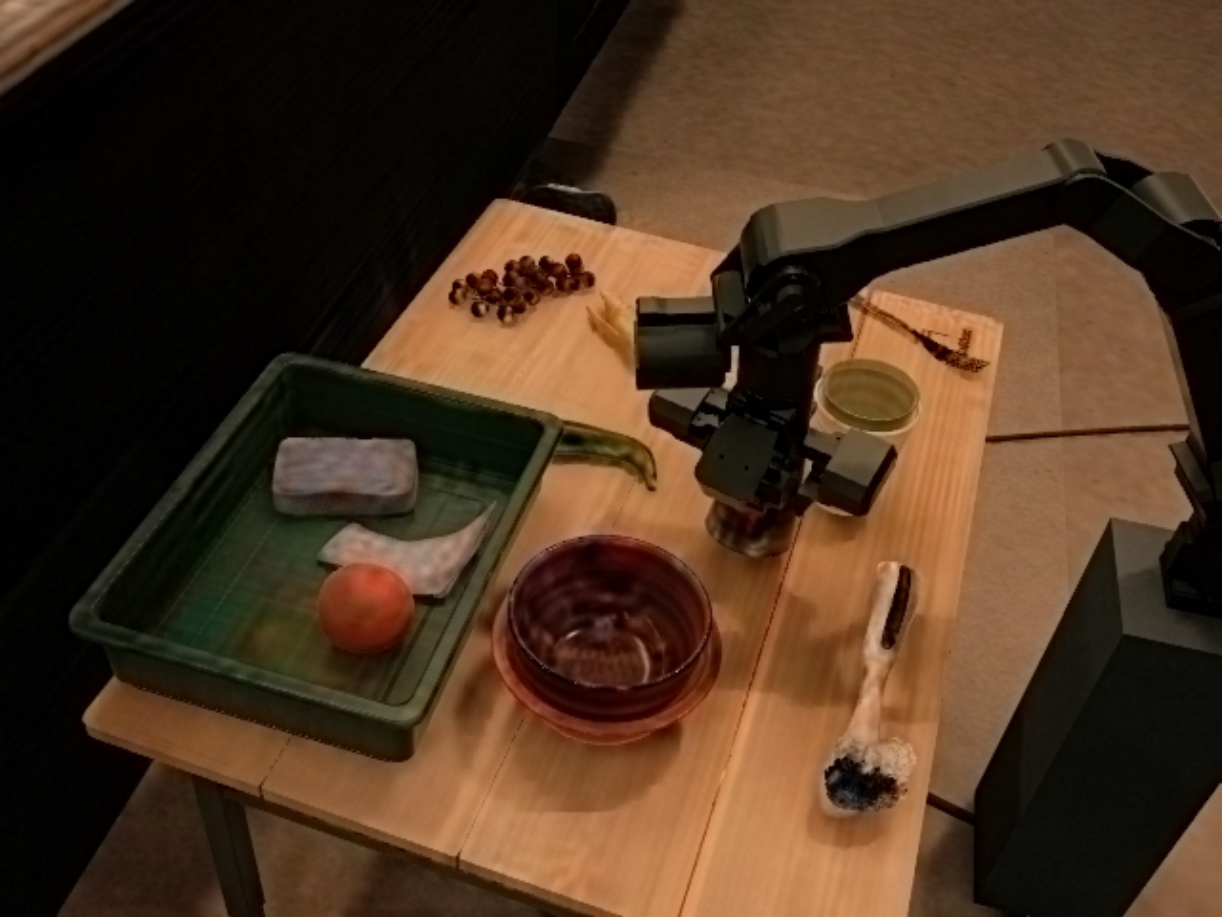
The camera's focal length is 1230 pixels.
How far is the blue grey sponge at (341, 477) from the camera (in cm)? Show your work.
Physical size ≈ 11.7 cm
Endpoints: (273, 476), (417, 479)
Size in the image = √((417 - 273)² + (479 - 476)²) = 144 px
Distance = focal length · physical size / size in the image = 1230 · 11.7 / 144 = 99.9 cm
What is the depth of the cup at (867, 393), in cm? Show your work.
Physical size ≈ 8.0 cm
Endpoints: (823, 381), (916, 408)
Size in the image = √((916 - 823)² + (408 - 381)²) = 97 px
Distance = focal length · physical size / size in the image = 1230 · 8.0 / 97 = 101.4 cm
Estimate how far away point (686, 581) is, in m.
0.885
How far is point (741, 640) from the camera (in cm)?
96.4
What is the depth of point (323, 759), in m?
0.857
